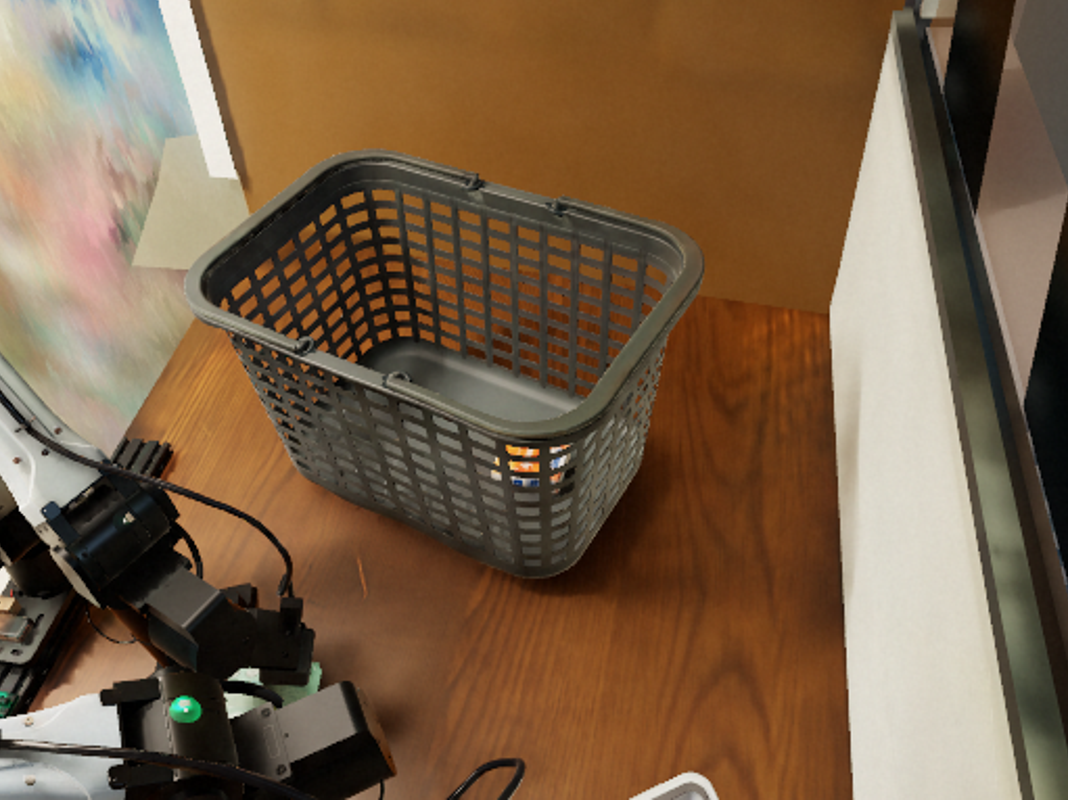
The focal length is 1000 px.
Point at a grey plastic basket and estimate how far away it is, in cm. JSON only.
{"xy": [368, 422], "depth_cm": 90.6}
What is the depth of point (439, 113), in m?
1.24
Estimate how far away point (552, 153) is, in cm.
122.2
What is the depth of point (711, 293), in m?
1.28
